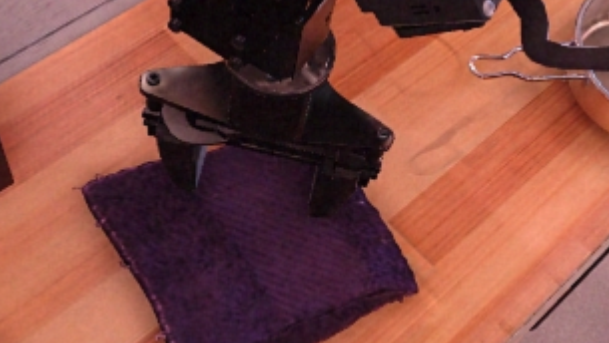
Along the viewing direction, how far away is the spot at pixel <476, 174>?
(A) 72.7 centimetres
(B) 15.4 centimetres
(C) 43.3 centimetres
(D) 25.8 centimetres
C
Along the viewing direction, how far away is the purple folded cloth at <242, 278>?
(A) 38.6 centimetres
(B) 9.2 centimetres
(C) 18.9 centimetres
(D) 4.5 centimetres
A
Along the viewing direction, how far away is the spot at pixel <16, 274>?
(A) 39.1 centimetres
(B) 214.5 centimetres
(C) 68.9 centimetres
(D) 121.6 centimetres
A
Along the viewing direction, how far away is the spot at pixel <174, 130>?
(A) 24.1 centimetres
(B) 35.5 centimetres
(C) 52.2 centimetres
B
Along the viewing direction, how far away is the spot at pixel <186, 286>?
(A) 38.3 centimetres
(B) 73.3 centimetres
A
